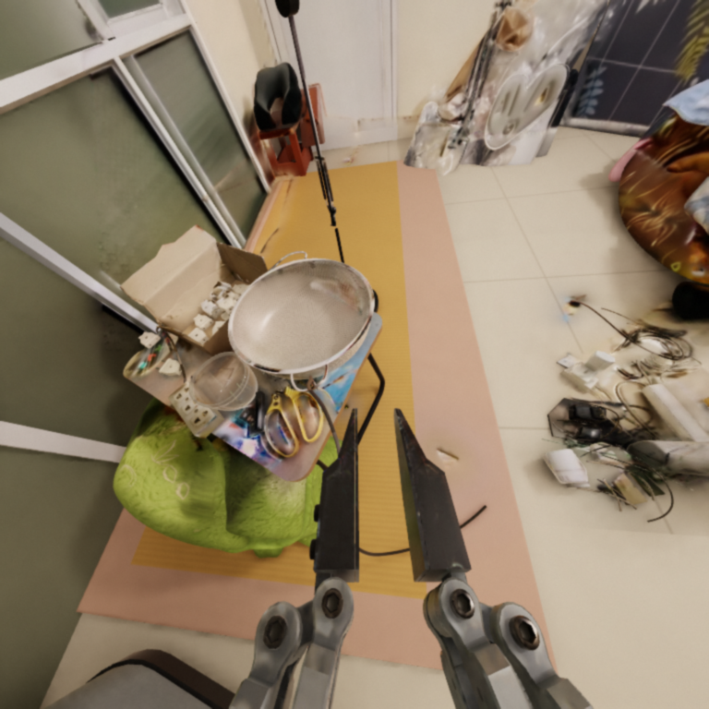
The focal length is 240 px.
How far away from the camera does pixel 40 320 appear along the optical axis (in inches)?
21.92

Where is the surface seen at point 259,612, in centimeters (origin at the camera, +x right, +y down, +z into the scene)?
(-21.5, 58.5, 55.4)

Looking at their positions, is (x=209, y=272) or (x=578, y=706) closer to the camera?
(x=578, y=706)

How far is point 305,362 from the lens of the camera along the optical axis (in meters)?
0.502

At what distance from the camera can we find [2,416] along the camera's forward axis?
0.500 metres

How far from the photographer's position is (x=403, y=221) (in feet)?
4.109

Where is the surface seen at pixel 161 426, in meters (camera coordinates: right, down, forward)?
(-0.371, 0.139, 0.469)

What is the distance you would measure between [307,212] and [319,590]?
64.70 inches

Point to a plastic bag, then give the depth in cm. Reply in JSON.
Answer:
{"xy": [422, 152], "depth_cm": 151.0}

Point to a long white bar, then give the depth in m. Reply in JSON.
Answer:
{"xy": [665, 402], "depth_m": 0.661}

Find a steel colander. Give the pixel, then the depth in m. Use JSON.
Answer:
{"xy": [282, 310], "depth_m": 0.583}

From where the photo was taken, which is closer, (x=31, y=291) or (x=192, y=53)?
(x=31, y=291)

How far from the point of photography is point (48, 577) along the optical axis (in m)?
0.561

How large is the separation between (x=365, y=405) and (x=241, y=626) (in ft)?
1.890

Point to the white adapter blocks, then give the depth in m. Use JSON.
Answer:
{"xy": [584, 372], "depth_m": 0.721}

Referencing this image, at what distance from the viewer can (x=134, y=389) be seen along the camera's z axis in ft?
2.485

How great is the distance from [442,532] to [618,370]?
3.383ft

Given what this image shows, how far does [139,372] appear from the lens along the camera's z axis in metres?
0.564

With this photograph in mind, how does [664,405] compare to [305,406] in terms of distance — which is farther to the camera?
[664,405]

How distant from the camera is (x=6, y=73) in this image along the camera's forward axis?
0.514 m

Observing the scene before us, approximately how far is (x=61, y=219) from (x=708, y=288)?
6.073ft
